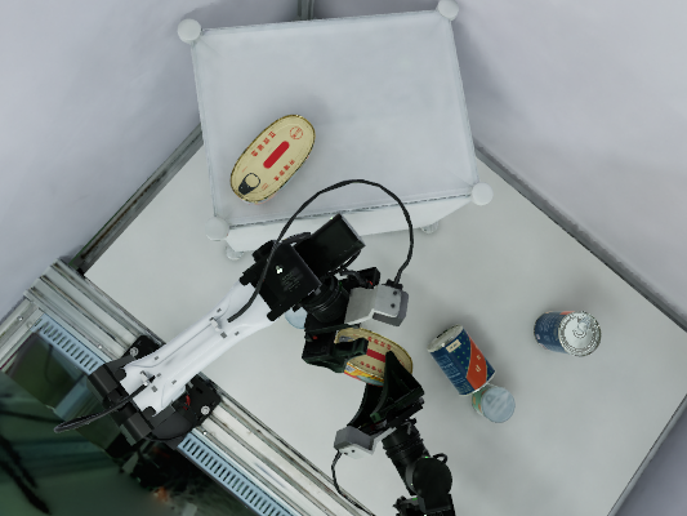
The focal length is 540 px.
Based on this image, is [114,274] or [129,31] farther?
[114,274]

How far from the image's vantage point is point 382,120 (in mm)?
830

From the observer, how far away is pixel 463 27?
2.939ft

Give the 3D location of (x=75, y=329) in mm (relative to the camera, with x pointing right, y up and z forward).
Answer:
(-513, -137, 1047)

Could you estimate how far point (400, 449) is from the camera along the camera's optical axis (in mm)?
827

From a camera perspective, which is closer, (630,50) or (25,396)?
(630,50)

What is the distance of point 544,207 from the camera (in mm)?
1217

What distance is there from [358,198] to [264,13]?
0.489 meters

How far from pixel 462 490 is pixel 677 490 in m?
0.429

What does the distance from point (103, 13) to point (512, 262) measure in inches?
34.29

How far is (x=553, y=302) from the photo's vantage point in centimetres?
114.8

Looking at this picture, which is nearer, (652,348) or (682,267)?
(682,267)

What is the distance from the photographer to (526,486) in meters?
1.106

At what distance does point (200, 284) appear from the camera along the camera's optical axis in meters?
1.077

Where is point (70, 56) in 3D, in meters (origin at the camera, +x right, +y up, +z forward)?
(-0.337, 0.249, 0.665)

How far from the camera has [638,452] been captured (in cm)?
113.7

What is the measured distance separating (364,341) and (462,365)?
1.236 ft
